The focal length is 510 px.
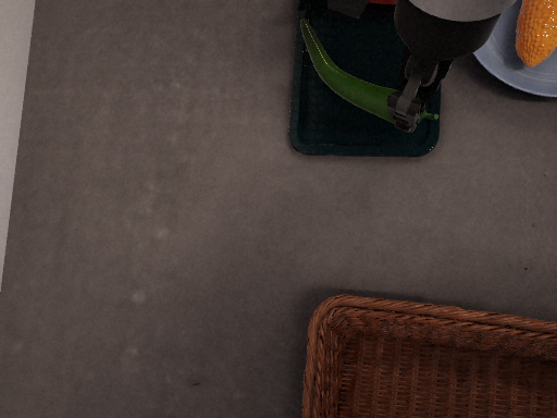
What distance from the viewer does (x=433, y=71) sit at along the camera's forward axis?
0.394 m

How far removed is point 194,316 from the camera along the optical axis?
589mm

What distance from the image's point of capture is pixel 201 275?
1.943ft

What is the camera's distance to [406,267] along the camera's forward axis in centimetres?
53.7

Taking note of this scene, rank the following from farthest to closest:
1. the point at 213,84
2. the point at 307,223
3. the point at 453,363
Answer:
the point at 213,84 → the point at 307,223 → the point at 453,363

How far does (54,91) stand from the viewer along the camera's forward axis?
0.674 m

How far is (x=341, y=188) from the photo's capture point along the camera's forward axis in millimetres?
564

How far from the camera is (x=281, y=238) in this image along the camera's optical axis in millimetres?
574

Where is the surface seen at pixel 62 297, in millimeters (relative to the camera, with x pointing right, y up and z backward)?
(-268, -110, -635)

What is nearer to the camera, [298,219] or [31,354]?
[298,219]

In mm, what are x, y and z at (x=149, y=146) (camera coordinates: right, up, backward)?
(-159, 77, -630)

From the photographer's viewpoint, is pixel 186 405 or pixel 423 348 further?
pixel 186 405

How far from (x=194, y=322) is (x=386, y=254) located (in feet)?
0.762

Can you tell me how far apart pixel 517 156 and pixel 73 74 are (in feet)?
1.799

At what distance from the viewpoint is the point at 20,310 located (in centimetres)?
64.8

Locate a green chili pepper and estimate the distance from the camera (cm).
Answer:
(360, 88), 51.6 cm

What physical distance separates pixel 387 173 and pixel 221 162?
0.193 metres

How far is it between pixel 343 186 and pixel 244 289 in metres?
0.160
